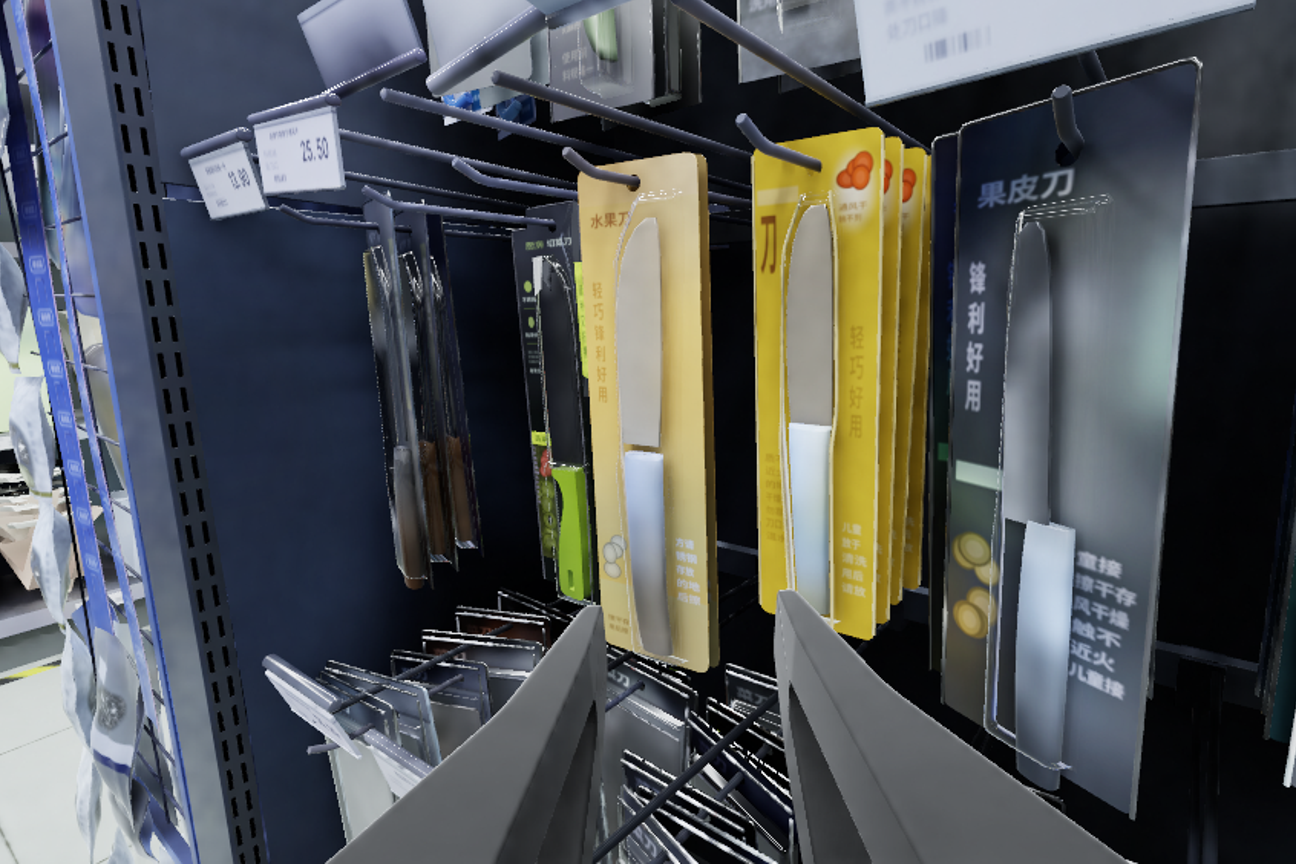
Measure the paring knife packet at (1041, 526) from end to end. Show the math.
Actual size: about 25.4 cm
Edges: (1019, 772), (1082, 89)
Size in the image = sqrt((1082 - 1019)^2 + (772 - 89)^2) = 686 px
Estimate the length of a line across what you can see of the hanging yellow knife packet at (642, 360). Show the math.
Actual size: about 26.6 cm
Edges: (637, 159), (650, 658)
Size in the image = sqrt((650 - 637)^2 + (658 - 159)^2) = 499 px
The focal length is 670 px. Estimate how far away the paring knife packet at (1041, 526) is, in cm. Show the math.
Distance from the camera = focal length * actual size / size in the image = 670 * 25.4 / 686 = 24.8 cm
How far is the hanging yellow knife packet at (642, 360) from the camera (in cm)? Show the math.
Distance from the camera = focal length * actual size / size in the image = 670 * 26.6 / 499 = 35.7 cm
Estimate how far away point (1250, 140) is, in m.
0.47
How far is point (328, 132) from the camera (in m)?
0.34
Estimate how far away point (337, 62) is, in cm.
33.2
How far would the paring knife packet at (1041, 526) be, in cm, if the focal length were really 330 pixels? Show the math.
Distance from the camera = focal length * actual size / size in the image = 330 * 25.4 / 686 = 12.2 cm
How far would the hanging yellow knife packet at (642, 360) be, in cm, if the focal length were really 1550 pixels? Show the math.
Distance from the camera = focal length * actual size / size in the image = 1550 * 26.6 / 499 = 82.6 cm
